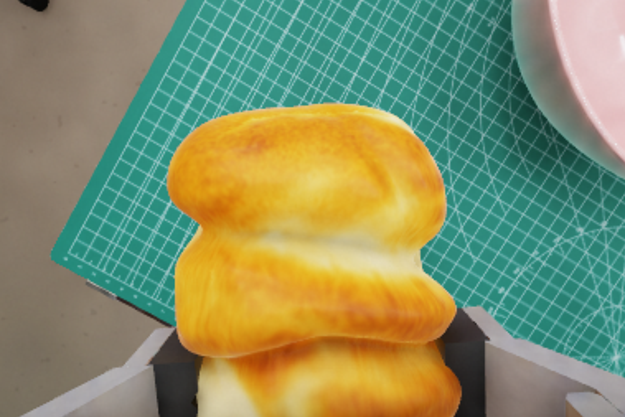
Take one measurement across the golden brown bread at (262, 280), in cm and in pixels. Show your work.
Physical size: about 4.8 cm
Opposite edges: (175, 288), (422, 268)
Apparent size = sqrt((422 - 175)^2 + (288 - 268)^2) = 248 px
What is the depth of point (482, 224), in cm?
22.4
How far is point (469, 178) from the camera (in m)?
0.221
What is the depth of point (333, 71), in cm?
21.4
